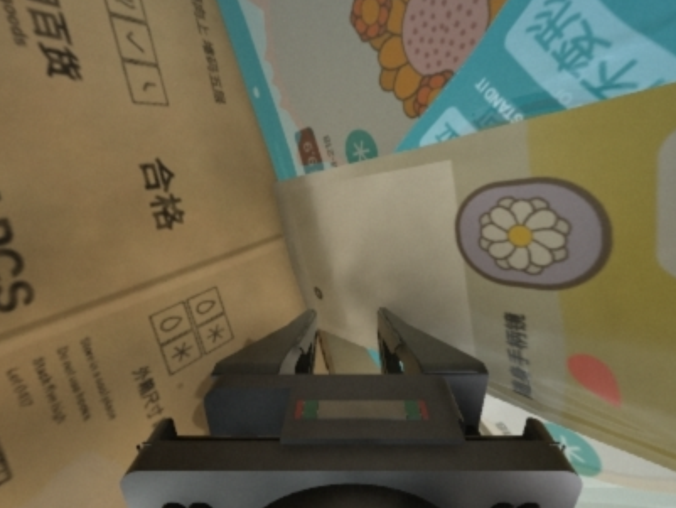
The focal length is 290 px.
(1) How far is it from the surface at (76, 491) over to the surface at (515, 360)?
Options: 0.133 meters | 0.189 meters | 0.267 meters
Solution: 0.189 meters
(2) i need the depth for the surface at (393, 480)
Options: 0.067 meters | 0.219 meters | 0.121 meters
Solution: 0.067 meters
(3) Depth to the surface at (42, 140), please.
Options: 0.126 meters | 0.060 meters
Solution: 0.126 meters
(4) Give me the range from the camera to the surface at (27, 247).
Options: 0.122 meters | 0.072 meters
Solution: 0.122 meters
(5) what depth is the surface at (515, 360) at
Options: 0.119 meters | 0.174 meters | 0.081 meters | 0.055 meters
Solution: 0.119 meters
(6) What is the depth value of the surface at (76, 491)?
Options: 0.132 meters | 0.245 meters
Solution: 0.132 meters
